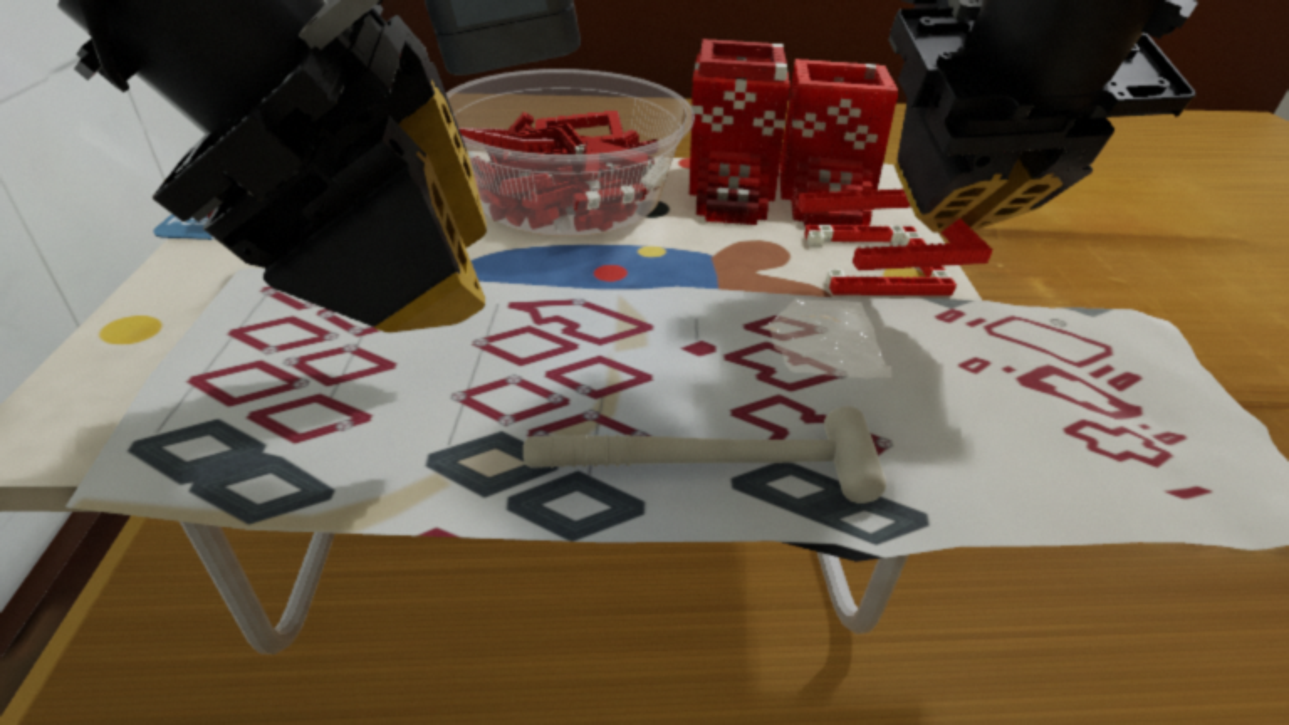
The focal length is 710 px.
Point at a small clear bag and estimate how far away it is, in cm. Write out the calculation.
Location: (821, 344)
Edge pixels: (772, 336), (875, 340)
Span in the image = sqrt((875 - 772)^2 + (340 - 336)^2) = 103 px
Actual span ≈ 5.7 cm
Distance = focal length * actual span / span in the image = 710 * 5.7 / 103 = 39.3 cm
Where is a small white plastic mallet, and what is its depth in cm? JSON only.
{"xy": [850, 422], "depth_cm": 29.7}
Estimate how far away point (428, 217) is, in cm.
21.5
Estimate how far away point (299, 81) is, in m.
0.189
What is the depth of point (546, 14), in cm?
20.3
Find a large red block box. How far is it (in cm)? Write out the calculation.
Location: (752, 141)
Edge pixels: (723, 223), (742, 77)
Span in the image = sqrt((742 - 723)^2 + (223 - 77)^2) = 147 px
Actual span ≈ 9.3 cm
Distance = focal length * actual span / span in the image = 710 * 9.3 / 147 = 44.9 cm
